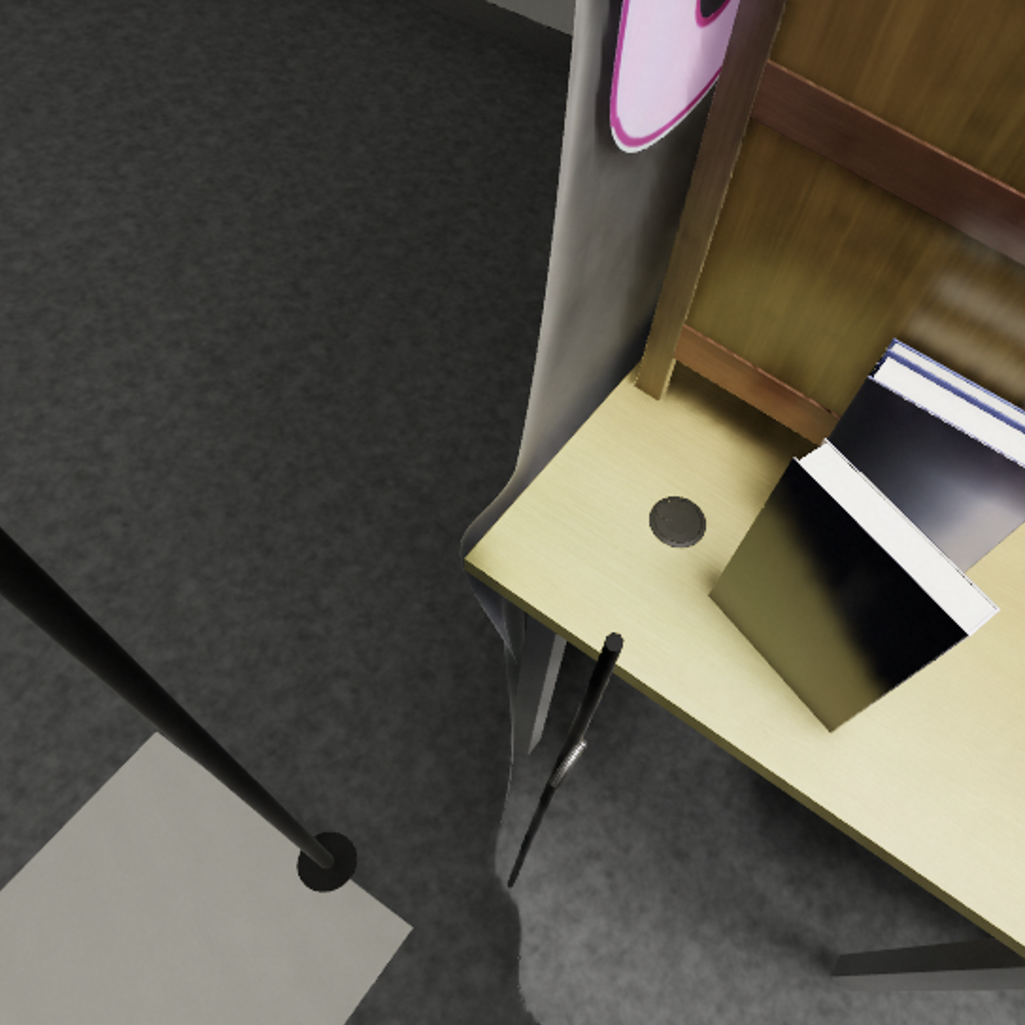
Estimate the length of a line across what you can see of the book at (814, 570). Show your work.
Actual size ≈ 17.2 cm
Edge pixels: (758, 514), (917, 672)
Size in pixels = √((917 − 758)² + (672 − 514)²) = 224 px
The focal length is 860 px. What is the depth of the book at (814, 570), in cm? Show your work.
Depth = focal length × actual size / size in pixels = 860 × 17.2 / 224 = 66.0 cm
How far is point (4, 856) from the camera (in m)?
1.30
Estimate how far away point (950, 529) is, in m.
0.72
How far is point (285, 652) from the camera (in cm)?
150.7
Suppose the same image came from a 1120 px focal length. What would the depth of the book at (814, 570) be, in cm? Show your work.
Depth = focal length × actual size / size in pixels = 1120 × 17.2 / 224 = 86.0 cm
